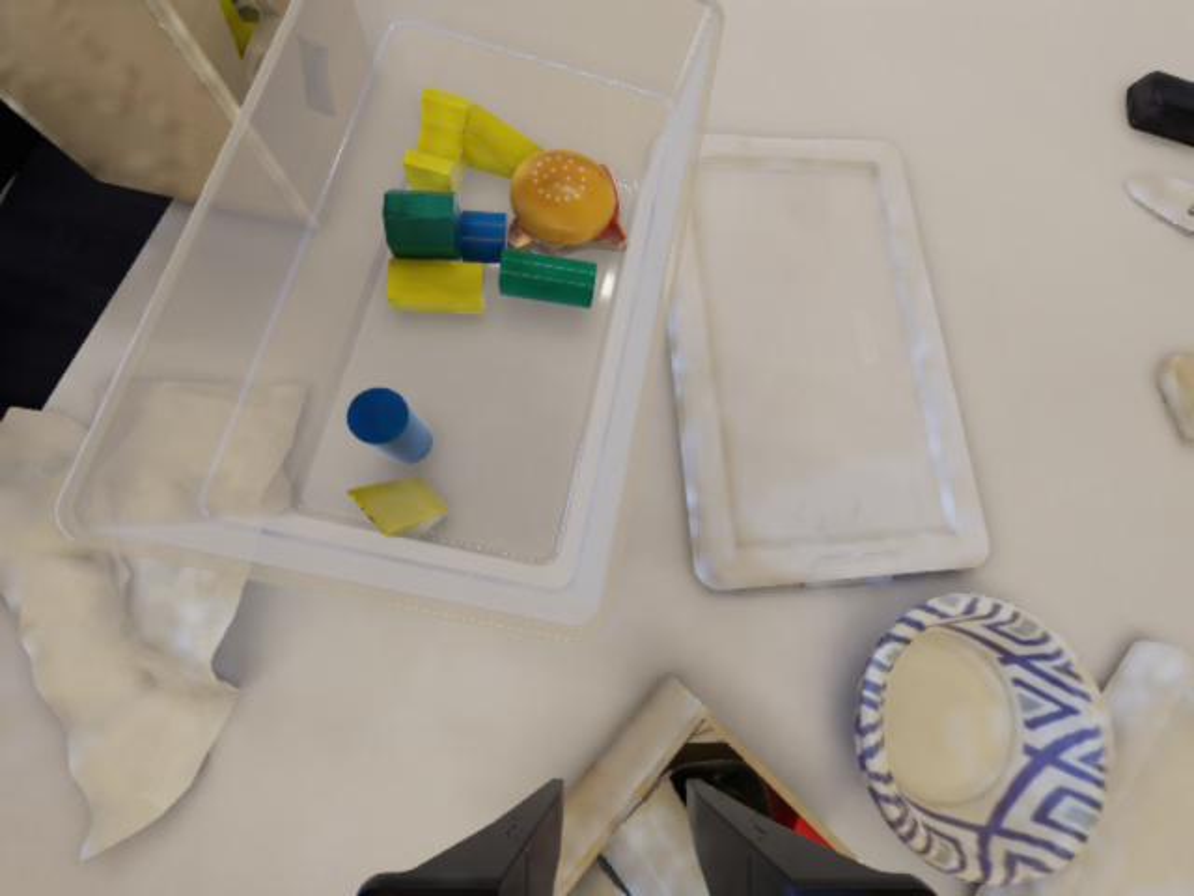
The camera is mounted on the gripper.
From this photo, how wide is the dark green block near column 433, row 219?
43 millimeters
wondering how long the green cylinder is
59 millimeters
